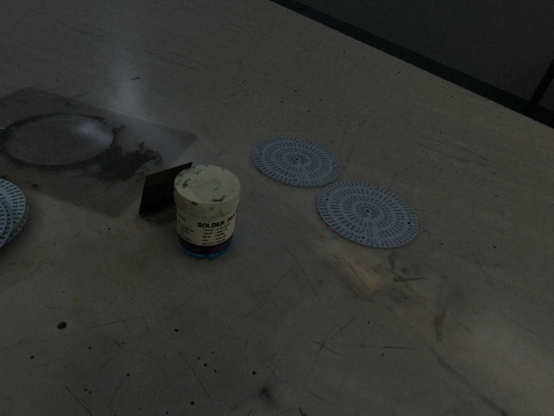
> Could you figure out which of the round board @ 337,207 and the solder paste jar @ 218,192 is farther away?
round board
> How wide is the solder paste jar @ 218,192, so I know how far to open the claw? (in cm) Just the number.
6.0
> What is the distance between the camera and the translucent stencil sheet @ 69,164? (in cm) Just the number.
49.0
